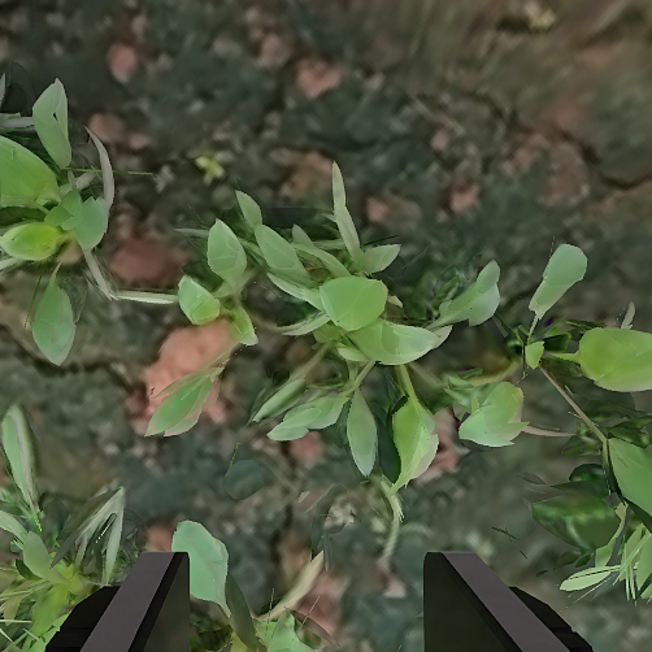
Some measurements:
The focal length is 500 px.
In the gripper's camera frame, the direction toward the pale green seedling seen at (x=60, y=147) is up.
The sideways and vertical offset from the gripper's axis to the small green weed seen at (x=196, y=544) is 2.9 centimeters to the left and 2.2 centimeters down.
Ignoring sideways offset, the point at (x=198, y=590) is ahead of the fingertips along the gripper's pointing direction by 8.1 centimeters.
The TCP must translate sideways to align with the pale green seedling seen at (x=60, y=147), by 6.8 centimeters to the left.
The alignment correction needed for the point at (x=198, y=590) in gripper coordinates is 2.8 centimeters to the left and 3.4 centimeters down.
